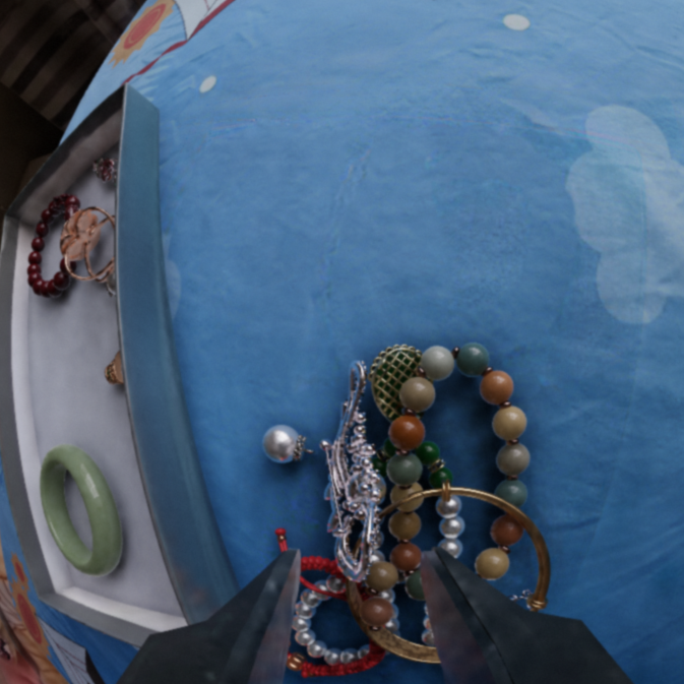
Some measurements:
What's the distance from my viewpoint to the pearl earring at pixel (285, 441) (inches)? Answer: Somewhere near 4.8 inches.
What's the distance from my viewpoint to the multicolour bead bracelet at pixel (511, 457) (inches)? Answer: Somewhere near 3.9 inches.
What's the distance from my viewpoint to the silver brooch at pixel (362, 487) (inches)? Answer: Somewhere near 3.9 inches.
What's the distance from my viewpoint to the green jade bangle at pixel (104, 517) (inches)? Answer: Somewhere near 6.0 inches.
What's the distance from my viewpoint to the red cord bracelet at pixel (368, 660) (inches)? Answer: Somewhere near 4.0 inches.
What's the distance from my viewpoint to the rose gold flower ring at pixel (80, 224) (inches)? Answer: Somewhere near 6.6 inches.
